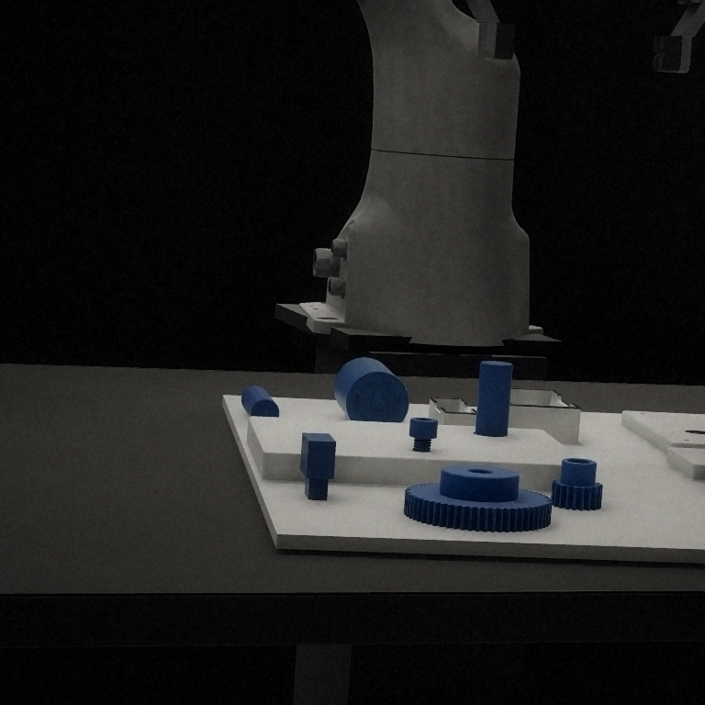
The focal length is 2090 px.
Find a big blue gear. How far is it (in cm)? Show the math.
Pixel: (467, 498)
Opposite edges: (404, 493), (551, 503)
Apparent size = √((551 - 404)² + (503 - 493)²) = 147 px
Real size ≈ 6.2 cm
Distance from the camera = focal length · real size / apparent size = 2090 · 6.2 / 147 = 88.1 cm
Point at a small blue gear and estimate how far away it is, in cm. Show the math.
Pixel: (576, 495)
Opposite edges: (552, 482), (603, 486)
Apparent size = √((603 - 552)² + (486 - 482)²) = 51 px
Real size ≈ 2.3 cm
Distance from the camera = focal length · real size / apparent size = 2090 · 2.3 / 51 = 94.3 cm
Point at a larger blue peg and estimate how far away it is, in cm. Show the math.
Pixel: (487, 423)
Opposite edges: (491, 436), (496, 361)
Apparent size = √((496 - 491)² + (436 - 361)²) = 75 px
Real size ≈ 3.7 cm
Distance from the camera = focal length · real size / apparent size = 2090 · 3.7 / 75 = 103.1 cm
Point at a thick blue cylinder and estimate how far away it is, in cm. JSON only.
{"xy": [381, 402], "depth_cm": 109.9}
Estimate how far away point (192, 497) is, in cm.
93.2
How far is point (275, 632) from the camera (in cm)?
78.7
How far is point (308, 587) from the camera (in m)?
0.779
